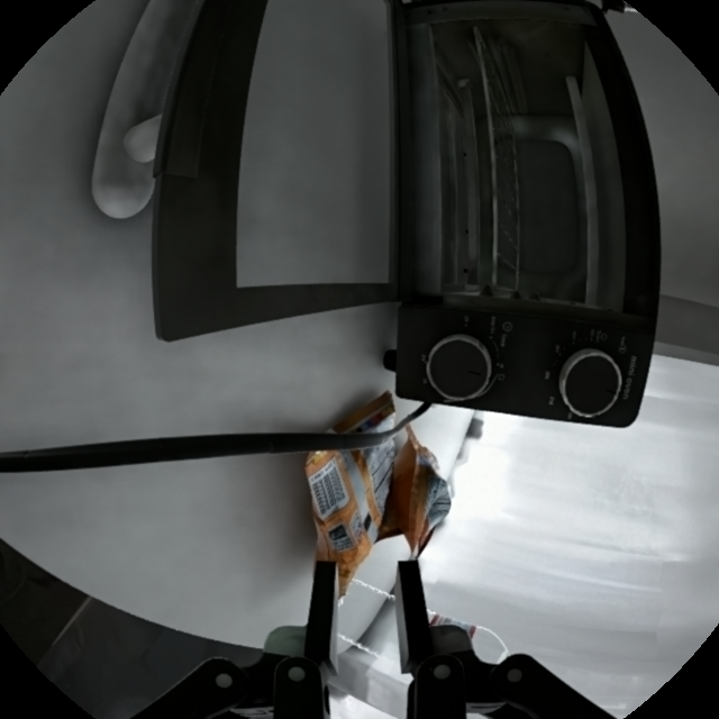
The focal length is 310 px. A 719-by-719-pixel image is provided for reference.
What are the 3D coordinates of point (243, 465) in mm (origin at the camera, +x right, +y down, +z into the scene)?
(-58, 53, 141)

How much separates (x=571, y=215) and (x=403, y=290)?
287 millimetres

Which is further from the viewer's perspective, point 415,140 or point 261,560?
point 415,140

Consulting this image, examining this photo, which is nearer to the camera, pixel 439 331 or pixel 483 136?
pixel 439 331

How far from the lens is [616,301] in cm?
18.3

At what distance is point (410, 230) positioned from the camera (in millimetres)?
197

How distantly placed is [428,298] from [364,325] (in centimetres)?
4.9

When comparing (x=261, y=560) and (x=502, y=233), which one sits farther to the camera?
(x=502, y=233)

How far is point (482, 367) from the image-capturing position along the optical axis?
17.9cm

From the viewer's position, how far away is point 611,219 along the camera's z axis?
0.184 m

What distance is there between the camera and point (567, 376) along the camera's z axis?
0.511 ft

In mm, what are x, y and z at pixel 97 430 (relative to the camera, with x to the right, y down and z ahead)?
(-92, 25, 79)

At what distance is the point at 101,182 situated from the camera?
58 mm

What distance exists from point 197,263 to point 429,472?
24.8cm

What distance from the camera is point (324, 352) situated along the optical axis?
7.25 inches

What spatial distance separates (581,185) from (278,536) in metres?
0.470

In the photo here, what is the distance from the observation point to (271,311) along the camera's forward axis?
92 mm

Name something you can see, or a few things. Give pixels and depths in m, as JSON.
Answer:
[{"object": "black power cord", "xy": [221, 445], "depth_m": 0.075}, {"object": "orange snack bag", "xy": [412, 491], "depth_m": 0.234}, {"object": "oven wire rack", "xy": [482, 62], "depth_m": 0.143}]
